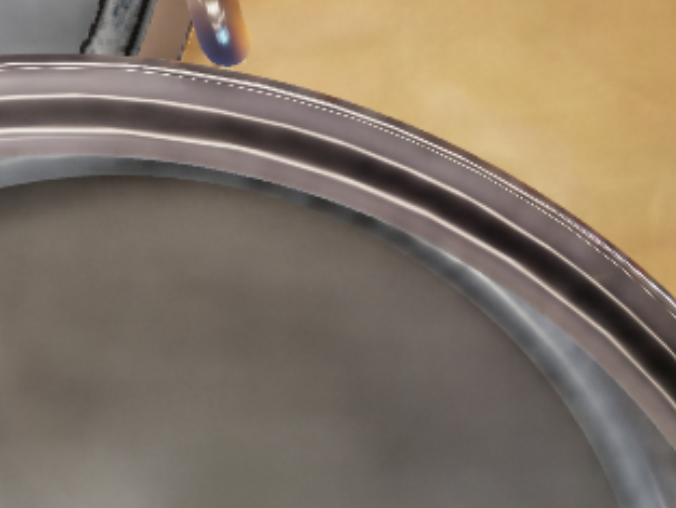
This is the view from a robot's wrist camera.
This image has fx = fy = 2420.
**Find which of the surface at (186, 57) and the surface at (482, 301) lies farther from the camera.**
The surface at (186, 57)

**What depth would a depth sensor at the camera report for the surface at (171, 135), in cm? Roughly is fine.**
14 cm

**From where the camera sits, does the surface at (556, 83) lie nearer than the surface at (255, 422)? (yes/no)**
No

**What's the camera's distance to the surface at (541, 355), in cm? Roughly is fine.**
17 cm

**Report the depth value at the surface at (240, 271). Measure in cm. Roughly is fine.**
17 cm

